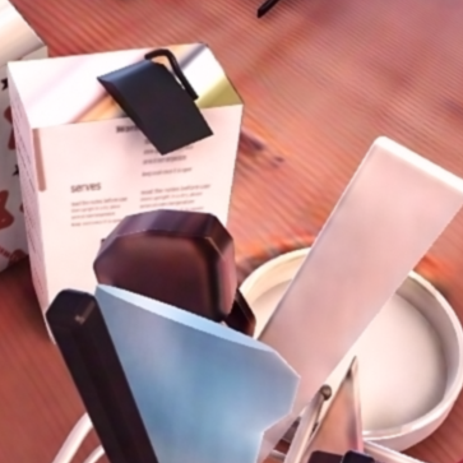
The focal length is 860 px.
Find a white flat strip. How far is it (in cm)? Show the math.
Location: (325, 299)
Edges: (294, 275), (364, 330)
Span in pixels = sqrt((364 - 294)^2 + (330 - 275)^2) = 89 px
Physical span: about 2.1 cm
Depth = focal length * physical span / span in pixels = 860 * 2.1 / 89 = 20.3 cm
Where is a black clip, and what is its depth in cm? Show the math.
Location: (163, 125)
Edges: (131, 119), (191, 84)
Span in pixels = sqrt((191 - 131)^2 + (119 - 84)^2) = 69 px
Physical span: about 2.4 cm
Depth = focal length * physical span / span in pixels = 860 * 2.4 / 69 = 29.9 cm
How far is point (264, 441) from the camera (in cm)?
23.7
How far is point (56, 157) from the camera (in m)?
0.292
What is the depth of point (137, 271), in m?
0.202
